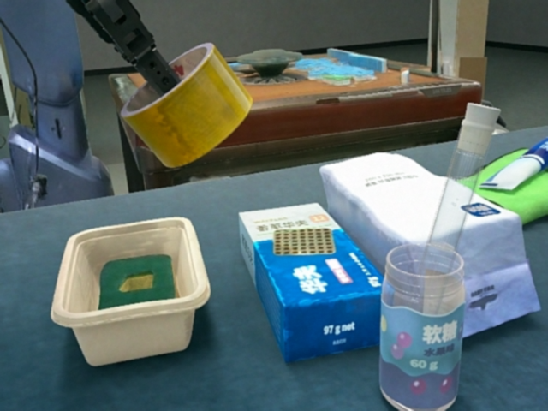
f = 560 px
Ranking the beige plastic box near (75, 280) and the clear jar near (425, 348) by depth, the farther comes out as the beige plastic box.
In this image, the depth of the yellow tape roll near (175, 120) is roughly 405 mm.
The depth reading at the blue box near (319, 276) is 485 mm.
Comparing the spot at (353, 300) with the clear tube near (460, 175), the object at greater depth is the spot at (353, 300).
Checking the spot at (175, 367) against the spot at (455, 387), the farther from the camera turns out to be the spot at (175, 367).
